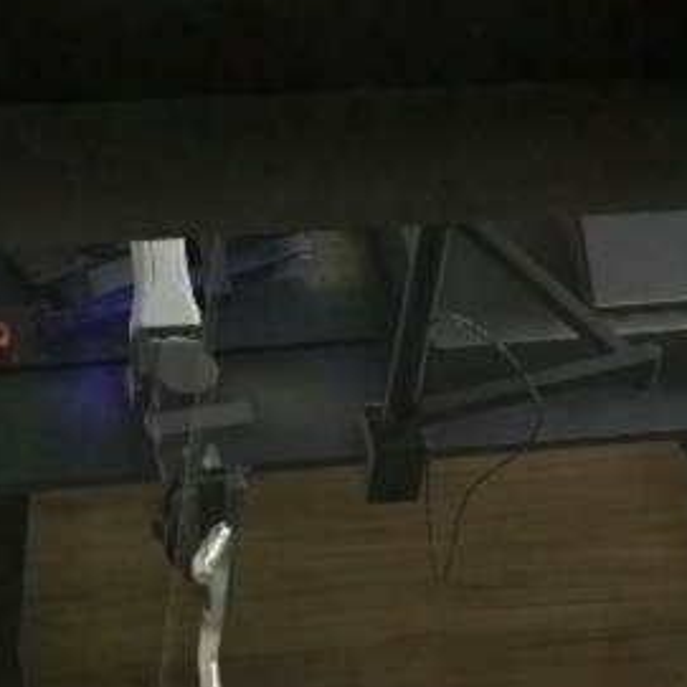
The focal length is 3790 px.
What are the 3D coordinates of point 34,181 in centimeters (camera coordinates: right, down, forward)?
(-15.2, -8.0, 187.6)

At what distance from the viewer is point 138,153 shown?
6.151 ft

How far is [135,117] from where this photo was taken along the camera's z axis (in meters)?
1.86

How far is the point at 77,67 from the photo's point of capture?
73.13 inches

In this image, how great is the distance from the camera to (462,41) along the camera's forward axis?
190.2 cm

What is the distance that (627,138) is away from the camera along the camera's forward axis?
193.2 centimetres

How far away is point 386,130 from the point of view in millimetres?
1895

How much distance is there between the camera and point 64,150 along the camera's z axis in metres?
1.86

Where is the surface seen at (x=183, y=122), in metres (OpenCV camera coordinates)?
(-0.078, -0.108, 1.865)

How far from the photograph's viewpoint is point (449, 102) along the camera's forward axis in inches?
74.35

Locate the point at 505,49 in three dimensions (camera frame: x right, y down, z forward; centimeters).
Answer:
(8.1, -14.7, 190.2)

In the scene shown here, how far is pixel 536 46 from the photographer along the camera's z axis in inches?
75.01
